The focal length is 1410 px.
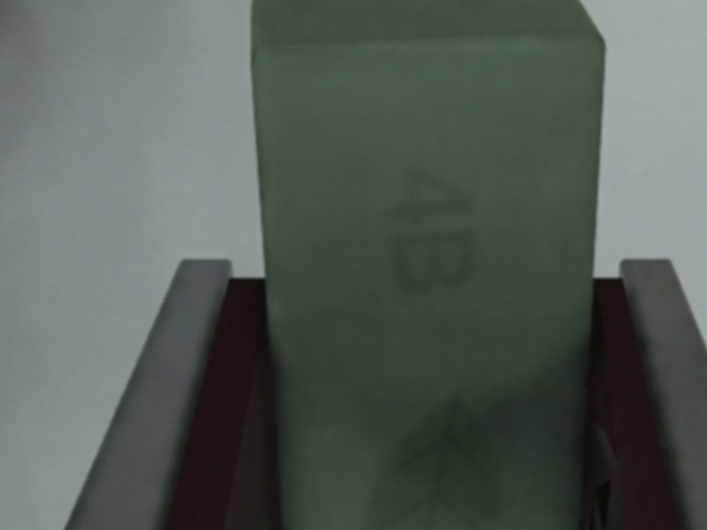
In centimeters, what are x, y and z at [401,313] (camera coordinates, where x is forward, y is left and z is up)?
(8.8, -0.3, -0.3)

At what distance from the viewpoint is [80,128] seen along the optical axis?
208mm

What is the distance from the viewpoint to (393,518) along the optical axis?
0.096 metres

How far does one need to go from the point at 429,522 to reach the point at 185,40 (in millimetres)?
120

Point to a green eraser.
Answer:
(445, 349)

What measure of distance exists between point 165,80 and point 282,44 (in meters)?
0.128

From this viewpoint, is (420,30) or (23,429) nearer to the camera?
(420,30)

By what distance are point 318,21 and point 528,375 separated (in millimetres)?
27

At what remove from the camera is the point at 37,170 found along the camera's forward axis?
211mm

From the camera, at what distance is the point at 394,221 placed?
85mm

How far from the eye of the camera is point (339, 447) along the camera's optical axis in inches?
3.67

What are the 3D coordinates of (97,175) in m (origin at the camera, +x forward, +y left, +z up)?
(0.212, 0.038, 0.013)

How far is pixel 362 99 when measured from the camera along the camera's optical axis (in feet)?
0.265

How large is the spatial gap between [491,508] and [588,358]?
0.043ft

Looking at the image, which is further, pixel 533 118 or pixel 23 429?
pixel 23 429

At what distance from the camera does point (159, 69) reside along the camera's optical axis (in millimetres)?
204

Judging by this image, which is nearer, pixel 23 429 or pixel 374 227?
pixel 374 227

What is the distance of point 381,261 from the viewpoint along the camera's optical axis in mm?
86
